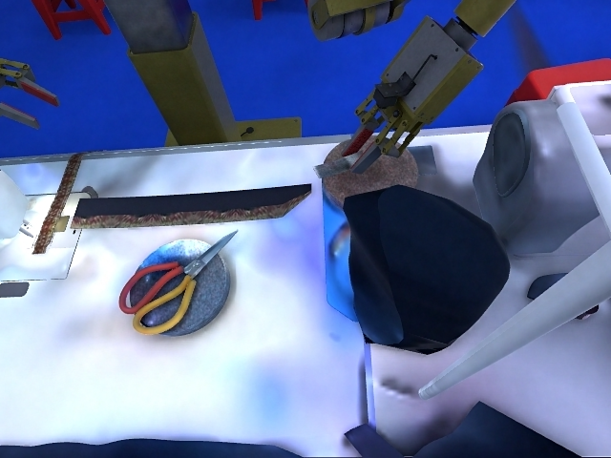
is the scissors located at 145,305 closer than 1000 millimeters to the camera yes
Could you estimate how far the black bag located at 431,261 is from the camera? It's about 423 millimeters away.
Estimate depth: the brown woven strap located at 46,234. The camera is 680 millimeters from the brown woven strap located at 46,234.
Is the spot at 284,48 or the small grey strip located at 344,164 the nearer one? The small grey strip located at 344,164, by the look of it.
